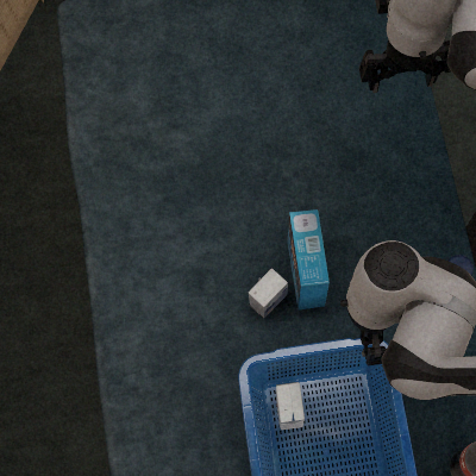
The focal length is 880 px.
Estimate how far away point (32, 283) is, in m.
2.374
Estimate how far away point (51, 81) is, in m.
2.574
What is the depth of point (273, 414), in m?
1.581
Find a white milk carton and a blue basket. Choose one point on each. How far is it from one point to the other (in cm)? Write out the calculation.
White milk carton: pixel (292, 402), depth ≈ 148.6 cm
Blue basket: pixel (260, 374), depth ≈ 155.5 cm
Offset across the image ≈ 7.1 cm
Depth offset = 155.5 - 148.6 = 6.9 cm
Straight-line distance = sqrt(offset across the image^2 + depth offset^2) = sqrt(7.1^2 + 6.9^2) = 9.9 cm
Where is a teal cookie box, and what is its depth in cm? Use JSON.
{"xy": [306, 225], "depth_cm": 153.7}
